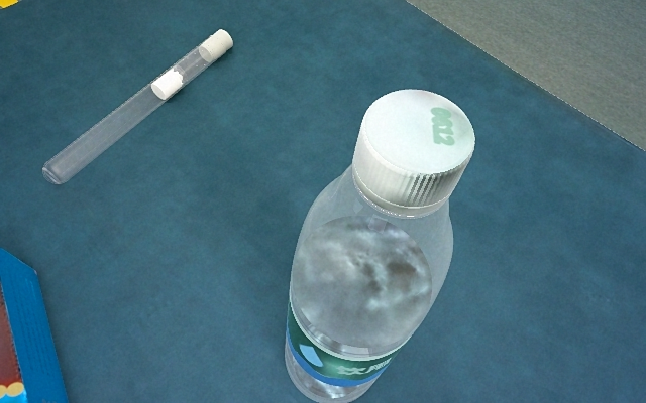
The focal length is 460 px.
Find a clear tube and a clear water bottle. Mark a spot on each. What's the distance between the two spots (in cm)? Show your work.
Clear tube: at (103, 138), depth ≈ 37.6 cm
Clear water bottle: at (350, 281), depth ≈ 15.8 cm
Difference in the image plane ≈ 20.7 cm
Depth difference = 37.6 − 15.8 = 21.8 cm
Distance = √(difference in the image plane² + depth difference²) = √(20.7² + 21.8²) = 30.1 cm
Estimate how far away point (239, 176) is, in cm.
38.4
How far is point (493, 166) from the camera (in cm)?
40.5
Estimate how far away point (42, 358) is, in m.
0.28
